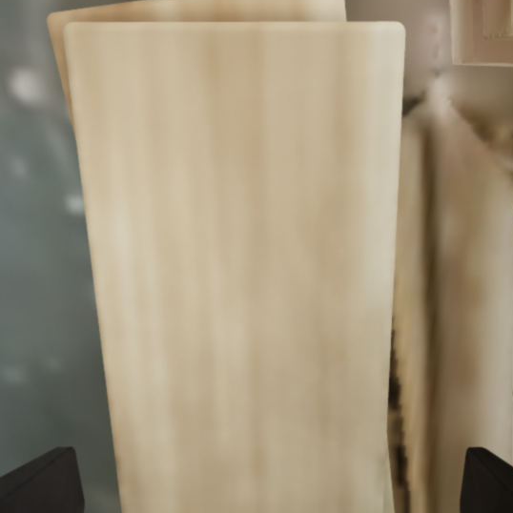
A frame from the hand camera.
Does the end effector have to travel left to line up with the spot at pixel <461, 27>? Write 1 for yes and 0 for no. 0
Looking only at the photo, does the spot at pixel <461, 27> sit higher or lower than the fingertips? higher
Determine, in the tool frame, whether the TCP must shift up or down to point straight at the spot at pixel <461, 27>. up
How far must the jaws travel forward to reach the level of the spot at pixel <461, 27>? roughly 4.0 centimeters
